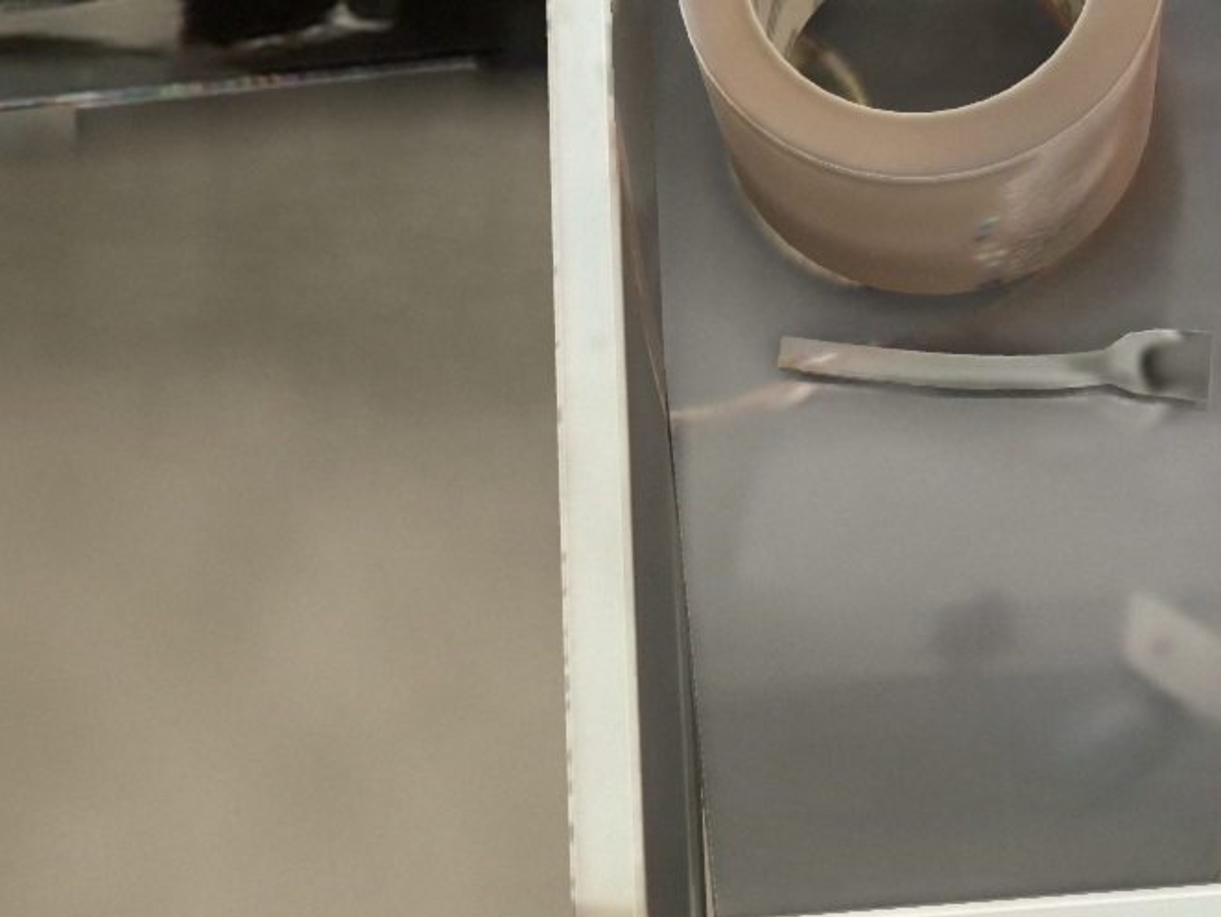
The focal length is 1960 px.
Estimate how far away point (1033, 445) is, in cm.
51.5
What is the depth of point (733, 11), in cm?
46.4
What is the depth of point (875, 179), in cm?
45.2
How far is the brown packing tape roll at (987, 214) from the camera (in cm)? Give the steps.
True size ≈ 10.5 cm
Opposite edges: (726, 147), (1143, 147)
Size in pixels = 1143 - 726 = 417 px
Depth = focal length × true size / size in pixels = 1960 × 10.5 / 417 = 49.4 cm
